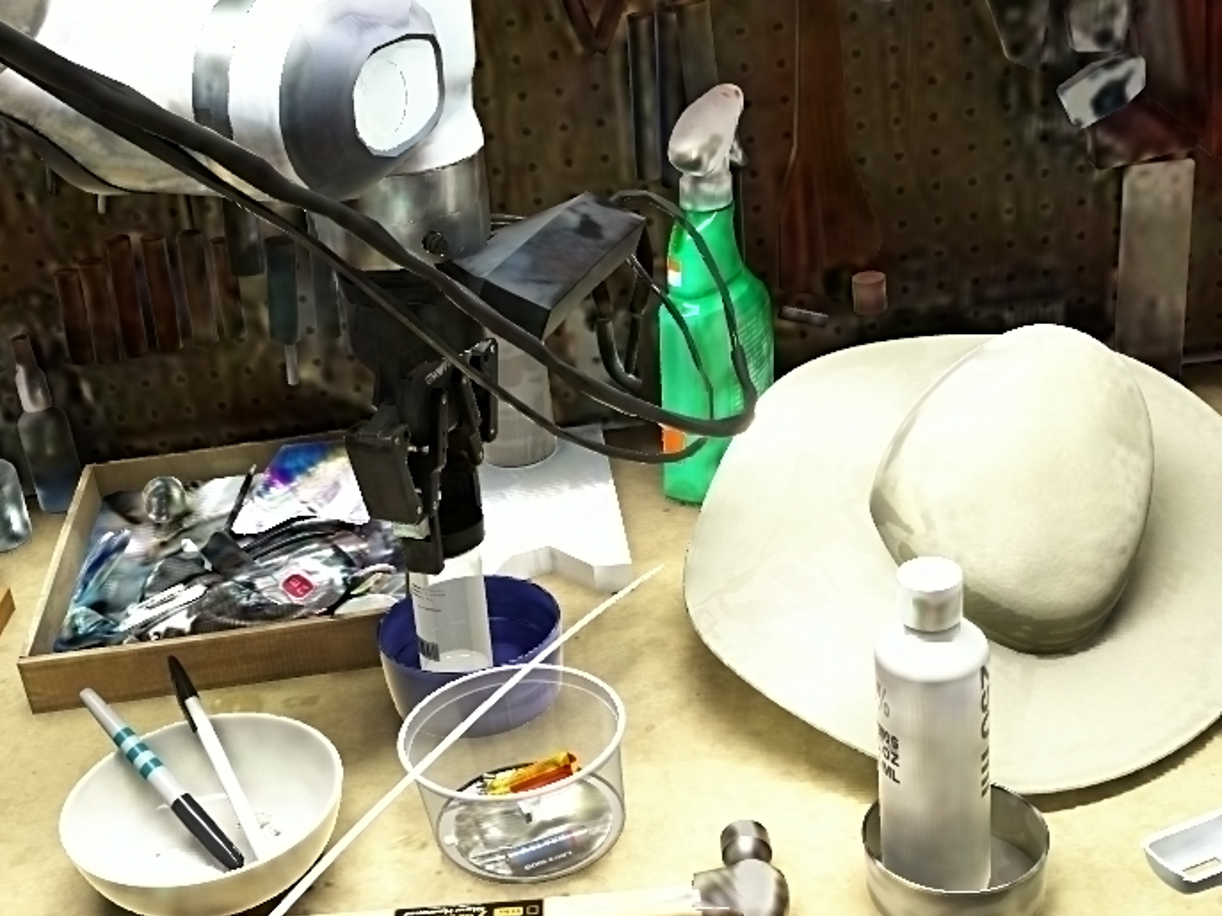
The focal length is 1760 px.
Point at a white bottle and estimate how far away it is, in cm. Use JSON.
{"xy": [922, 776], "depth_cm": 78.8}
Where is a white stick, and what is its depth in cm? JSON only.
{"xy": [411, 776], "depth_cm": 86.2}
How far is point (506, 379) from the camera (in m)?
1.209
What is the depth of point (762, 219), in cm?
125.6
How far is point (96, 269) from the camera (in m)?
1.239
